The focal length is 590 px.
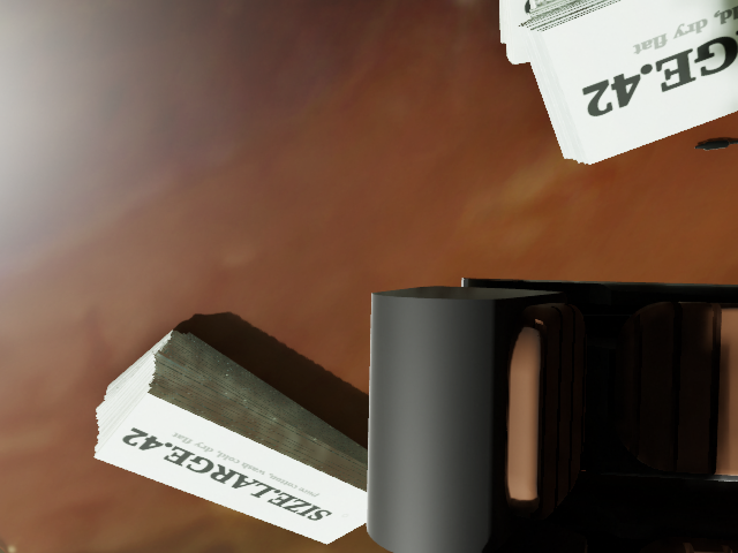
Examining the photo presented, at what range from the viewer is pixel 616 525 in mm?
61

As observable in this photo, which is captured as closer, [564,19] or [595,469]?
[595,469]

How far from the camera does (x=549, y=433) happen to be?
0.047m

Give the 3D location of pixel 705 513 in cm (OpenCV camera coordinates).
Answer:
(3.6, 2.5, 6.3)

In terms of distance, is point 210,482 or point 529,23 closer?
point 529,23

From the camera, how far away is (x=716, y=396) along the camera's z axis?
2.37 inches

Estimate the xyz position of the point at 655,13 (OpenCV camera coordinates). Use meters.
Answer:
(0.063, -0.058, 0.129)

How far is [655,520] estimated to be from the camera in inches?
2.42

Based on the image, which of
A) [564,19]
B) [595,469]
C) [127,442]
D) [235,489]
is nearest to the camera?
[595,469]

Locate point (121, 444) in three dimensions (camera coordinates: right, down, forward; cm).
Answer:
(-8.6, 5.8, 20.4)

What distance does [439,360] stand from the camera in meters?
0.043

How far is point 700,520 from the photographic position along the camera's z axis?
0.202ft

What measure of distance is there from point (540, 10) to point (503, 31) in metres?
0.035

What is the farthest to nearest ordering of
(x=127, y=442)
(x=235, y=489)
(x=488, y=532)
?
1. (x=235, y=489)
2. (x=127, y=442)
3. (x=488, y=532)

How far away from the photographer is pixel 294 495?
0.778 feet

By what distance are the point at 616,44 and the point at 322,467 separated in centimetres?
17.9

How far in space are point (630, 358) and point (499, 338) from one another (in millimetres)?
24

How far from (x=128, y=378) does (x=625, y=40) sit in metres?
0.185

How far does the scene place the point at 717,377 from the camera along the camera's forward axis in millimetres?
60

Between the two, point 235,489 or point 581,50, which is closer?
point 581,50

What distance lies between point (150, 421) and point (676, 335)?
0.181 m

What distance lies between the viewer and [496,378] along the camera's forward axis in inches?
1.75
